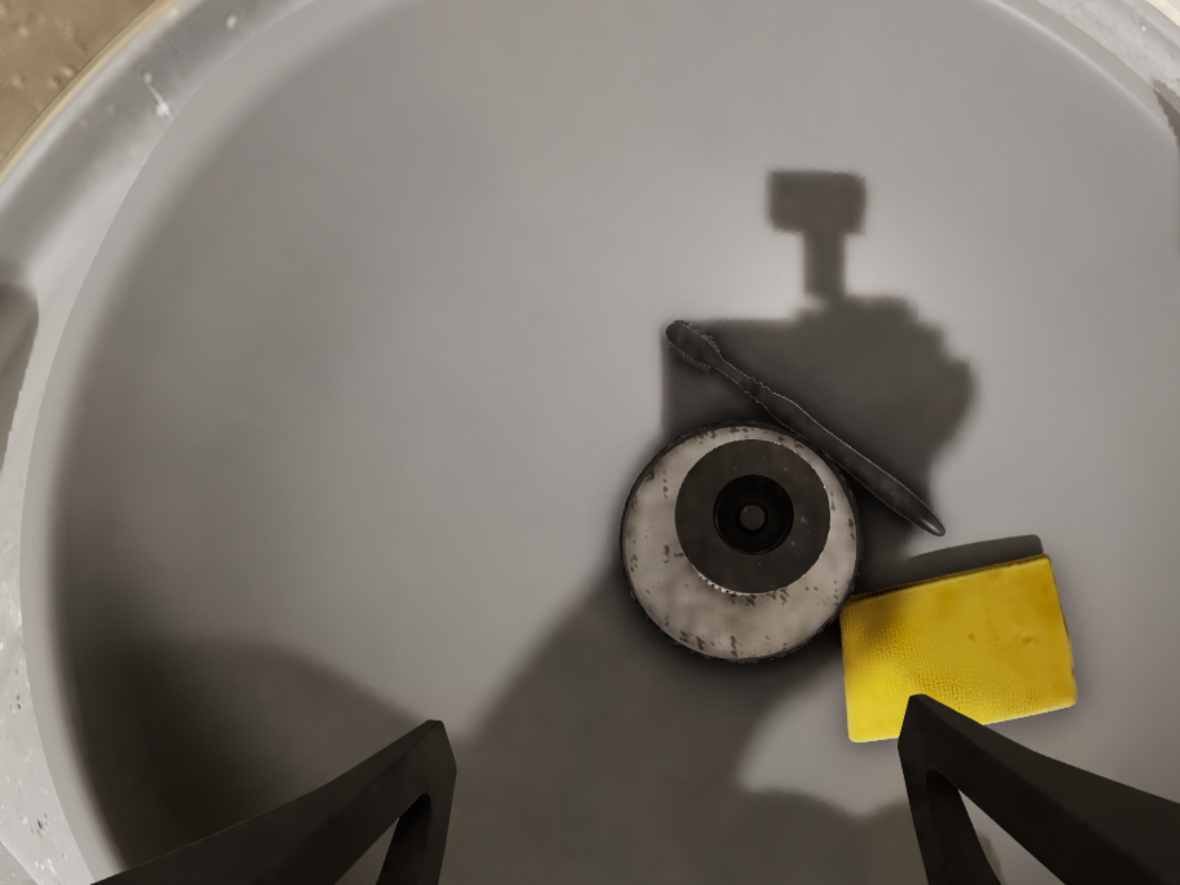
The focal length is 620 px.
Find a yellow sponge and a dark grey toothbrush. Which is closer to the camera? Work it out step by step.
Yellow sponge: at (1016, 638), depth ≈ 25.9 cm
Dark grey toothbrush: at (880, 483), depth ≈ 31.9 cm
Compare the depths: 25.9 < 31.9
Answer: yellow sponge
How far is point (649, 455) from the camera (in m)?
0.354
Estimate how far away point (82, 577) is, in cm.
15.0
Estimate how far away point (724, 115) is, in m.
0.272
